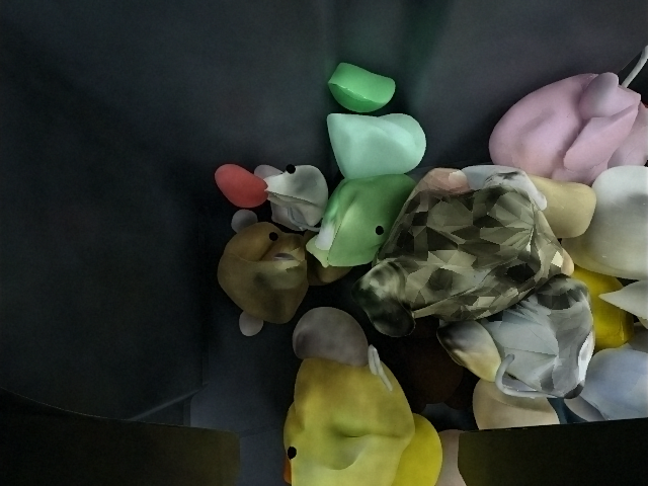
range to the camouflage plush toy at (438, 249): 3.2 inches
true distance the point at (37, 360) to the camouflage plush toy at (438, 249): 4.2 inches
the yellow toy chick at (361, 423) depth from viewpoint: 3.4 inches
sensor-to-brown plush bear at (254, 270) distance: 4.1 inches
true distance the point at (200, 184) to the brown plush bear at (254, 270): 2.5 inches
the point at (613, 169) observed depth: 3.7 inches
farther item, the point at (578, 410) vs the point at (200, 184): the point at (200, 184)
